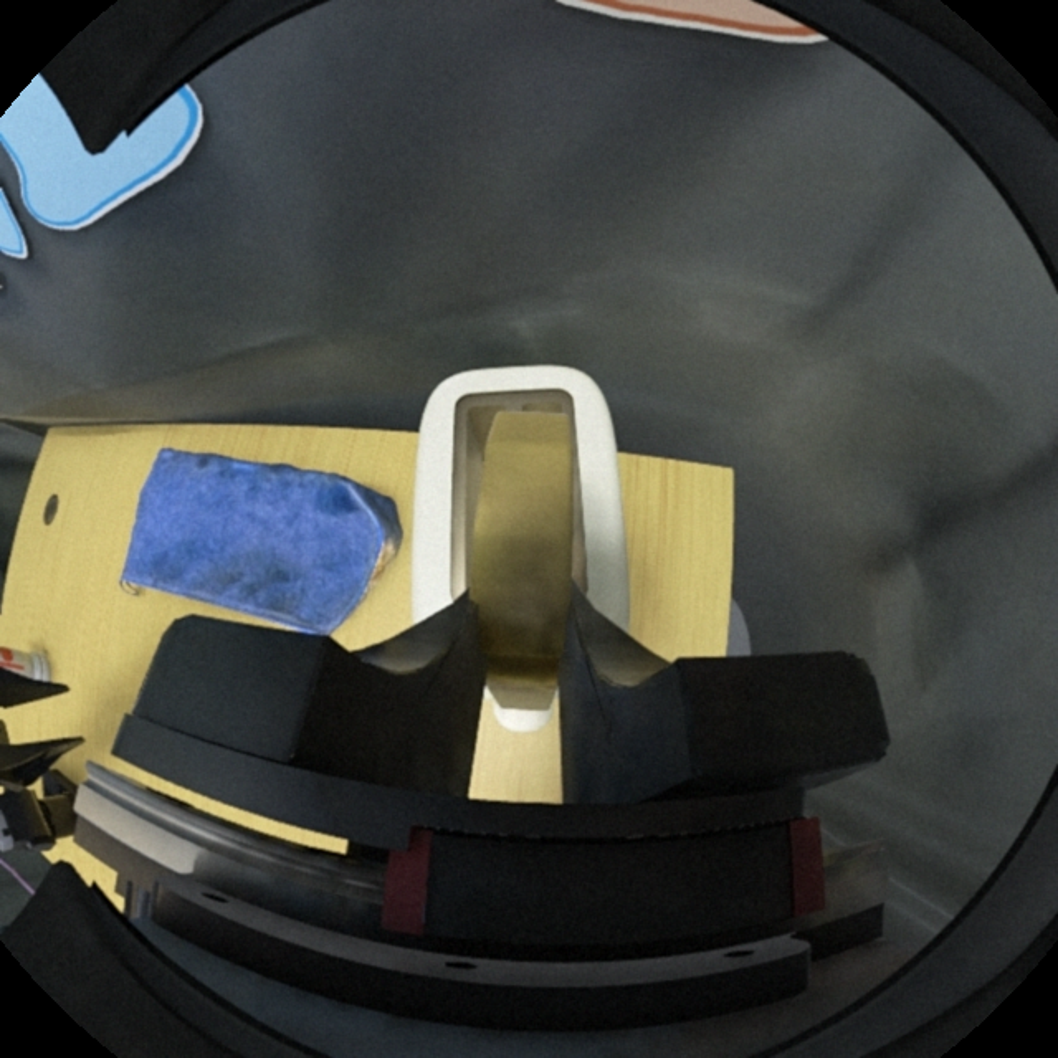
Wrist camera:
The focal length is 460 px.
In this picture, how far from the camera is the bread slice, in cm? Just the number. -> 11.4
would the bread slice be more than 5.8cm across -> No.
